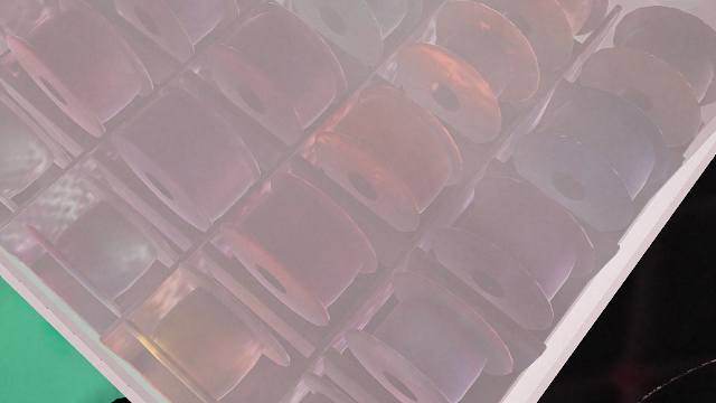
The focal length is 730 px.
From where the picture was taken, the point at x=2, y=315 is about 171 millimeters away.
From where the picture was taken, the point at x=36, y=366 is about 165 millimeters away.
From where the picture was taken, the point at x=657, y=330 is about 181 millimeters away.
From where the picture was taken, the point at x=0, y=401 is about 165 millimeters away.
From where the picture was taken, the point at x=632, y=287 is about 185 millimeters away.
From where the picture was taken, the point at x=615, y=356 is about 178 millimeters away.
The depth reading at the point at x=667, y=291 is 185 millimeters.
